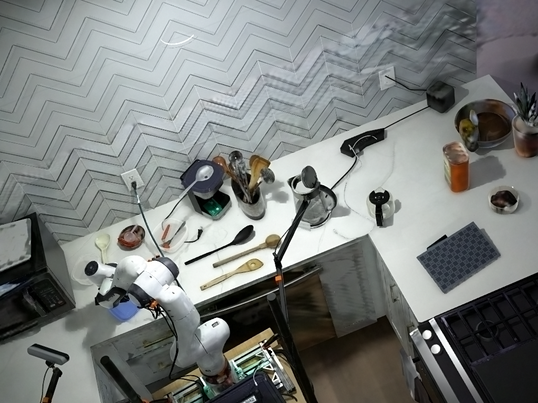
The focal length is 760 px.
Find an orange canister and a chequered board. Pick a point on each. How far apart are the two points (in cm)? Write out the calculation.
Orange canister: pixel (459, 159), depth: about 332.2 cm
Chequered board: pixel (469, 247), depth: about 322.8 cm
Offset in the image plane: about 37.7 cm
Depth offset = 332.2 - 322.8 = 9.4 cm
Total distance = sqrt(offset in the image plane^2 + depth offset^2) = sqrt(37.7^2 + 9.4^2) = 38.9 cm
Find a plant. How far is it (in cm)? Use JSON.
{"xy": [527, 115], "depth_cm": 337.5}
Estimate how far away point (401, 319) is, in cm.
362.5
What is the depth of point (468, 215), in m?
3.37
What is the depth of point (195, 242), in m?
3.61
